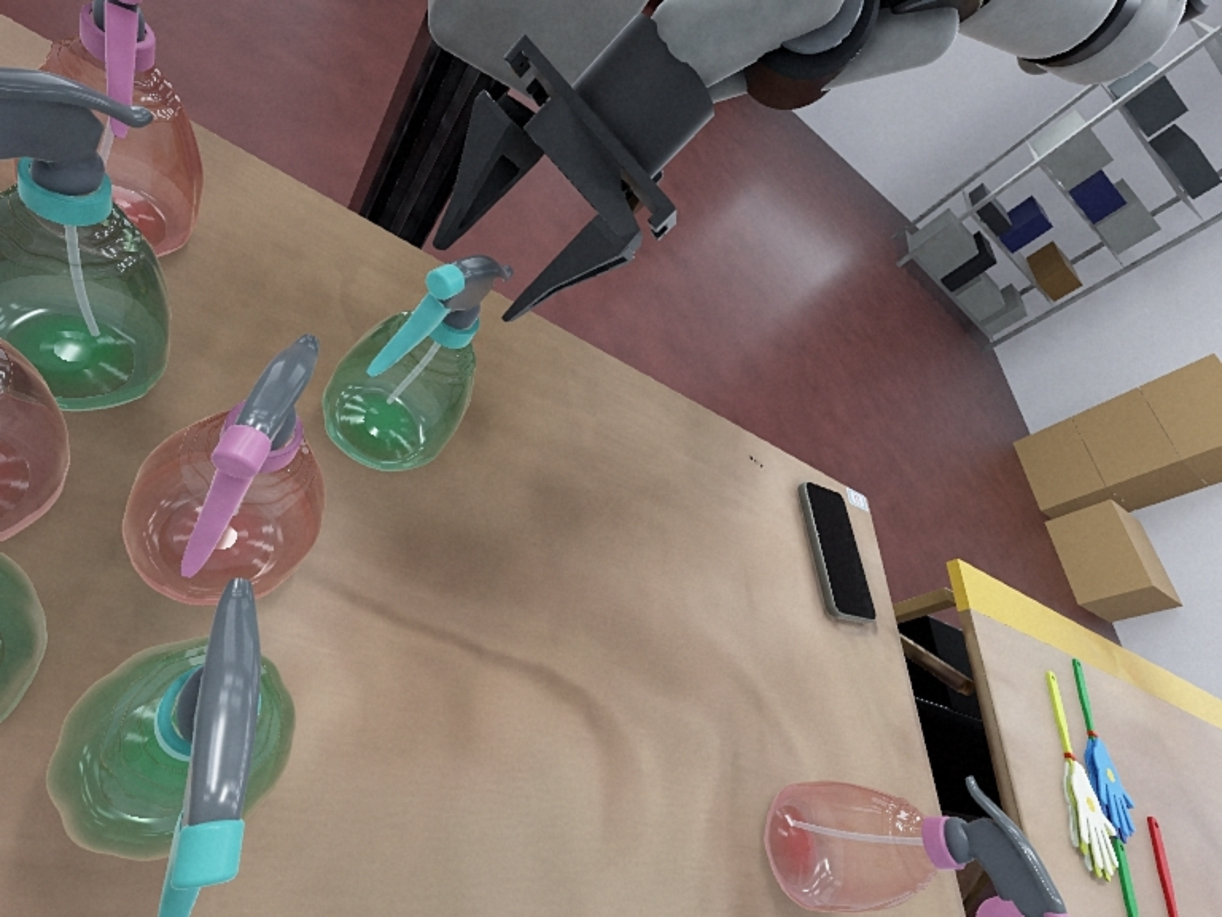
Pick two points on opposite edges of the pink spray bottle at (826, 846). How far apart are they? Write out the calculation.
True size ≈ 11.4 cm
Endpoints: (765, 846), (924, 846)
Size in the image = 924 − 765 = 159 px
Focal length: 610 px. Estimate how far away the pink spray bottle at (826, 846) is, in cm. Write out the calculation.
Distance from the camera = focal length × true size / size in the image = 610 × 11.4 / 159 = 43.7 cm
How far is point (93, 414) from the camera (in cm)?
34.2
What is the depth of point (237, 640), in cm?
18.6
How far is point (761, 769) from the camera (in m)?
0.513
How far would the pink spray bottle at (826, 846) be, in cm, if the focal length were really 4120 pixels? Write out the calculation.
Distance from the camera = focal length × true size / size in the image = 4120 × 11.4 / 159 = 295.4 cm
